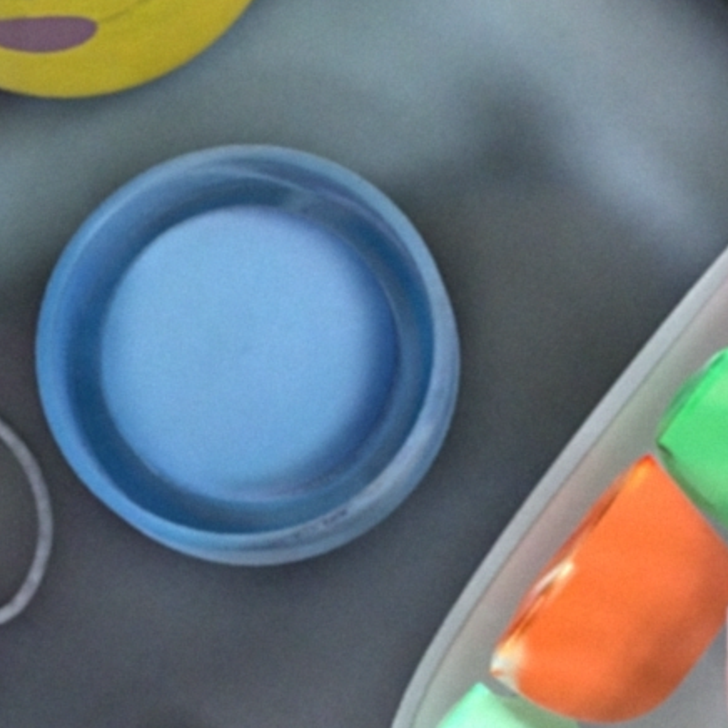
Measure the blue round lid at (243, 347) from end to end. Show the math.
Physical span ~ 9.4 cm
Opposite edges: (100, 204), (399, 503)
Span in pixels = sqrt((399 - 100)**2 + (503 - 204)**2) = 423 px
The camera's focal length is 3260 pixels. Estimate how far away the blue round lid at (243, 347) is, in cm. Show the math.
Distance = focal length * physical span / span in pixels = 3260 * 9.4 / 423 = 72.4 cm
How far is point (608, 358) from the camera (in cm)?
75.2
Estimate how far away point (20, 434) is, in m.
0.748
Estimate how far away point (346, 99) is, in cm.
76.3
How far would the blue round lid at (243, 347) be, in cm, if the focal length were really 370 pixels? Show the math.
Distance = focal length * physical span / span in pixels = 370 * 9.4 / 423 = 8.2 cm
